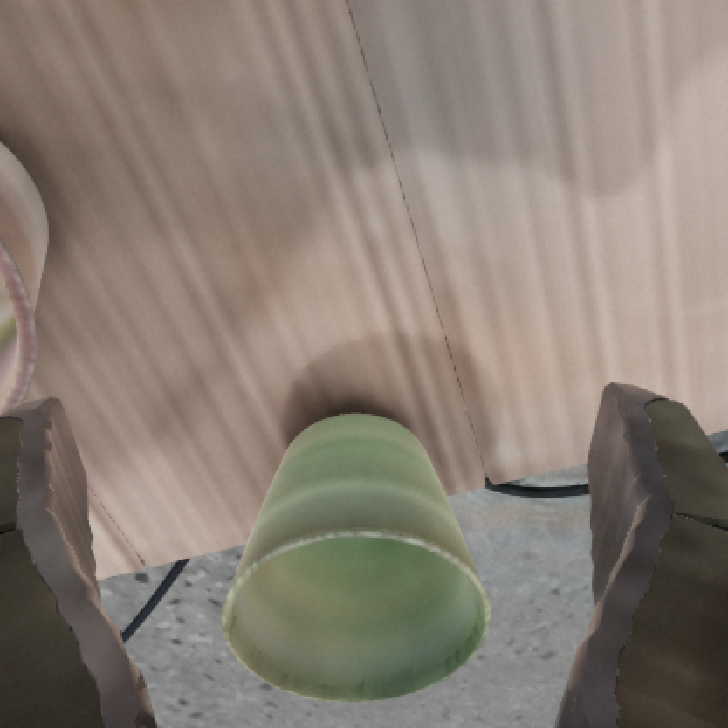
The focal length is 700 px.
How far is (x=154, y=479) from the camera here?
0.896 ft

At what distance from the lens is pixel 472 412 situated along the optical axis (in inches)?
10.13

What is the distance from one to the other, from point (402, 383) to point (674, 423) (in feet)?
0.447

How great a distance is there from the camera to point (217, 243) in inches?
8.55

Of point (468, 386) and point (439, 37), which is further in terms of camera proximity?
point (468, 386)

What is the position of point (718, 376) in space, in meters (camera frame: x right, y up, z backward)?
(0.127, -0.004, -0.250)

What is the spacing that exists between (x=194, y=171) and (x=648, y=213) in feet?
0.456

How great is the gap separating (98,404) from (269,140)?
0.116 metres

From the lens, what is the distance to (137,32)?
0.182 metres

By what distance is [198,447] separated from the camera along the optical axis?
0.868ft

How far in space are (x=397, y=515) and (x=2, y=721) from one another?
0.136 metres

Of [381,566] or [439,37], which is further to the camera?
[381,566]

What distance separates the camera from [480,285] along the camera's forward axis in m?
0.227

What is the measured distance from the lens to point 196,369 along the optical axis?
24.4cm

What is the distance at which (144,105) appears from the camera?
19.3 cm

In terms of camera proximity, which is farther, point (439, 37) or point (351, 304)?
point (351, 304)

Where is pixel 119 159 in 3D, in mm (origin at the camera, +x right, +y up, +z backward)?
(-71, 60, -202)
